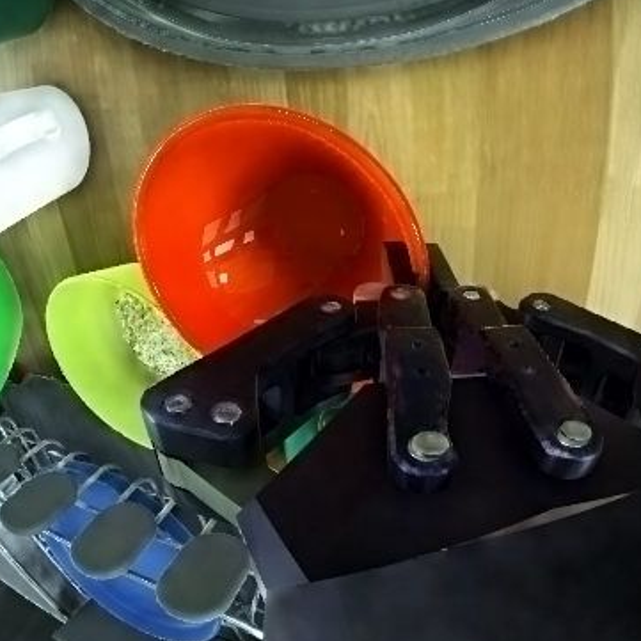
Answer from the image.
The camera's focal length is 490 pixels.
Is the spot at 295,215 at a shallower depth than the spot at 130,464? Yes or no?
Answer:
yes
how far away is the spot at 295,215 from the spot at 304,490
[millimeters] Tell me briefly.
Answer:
Looks like 146 millimetres.
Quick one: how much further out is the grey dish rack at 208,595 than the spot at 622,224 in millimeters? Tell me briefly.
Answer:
36 millimetres more distance.
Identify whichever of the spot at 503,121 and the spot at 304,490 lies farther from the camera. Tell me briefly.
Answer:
The spot at 503,121 lies farther out.
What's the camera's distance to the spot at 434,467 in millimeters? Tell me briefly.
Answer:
71 millimetres or so.
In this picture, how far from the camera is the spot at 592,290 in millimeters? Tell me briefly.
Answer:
I'd say 195 millimetres.
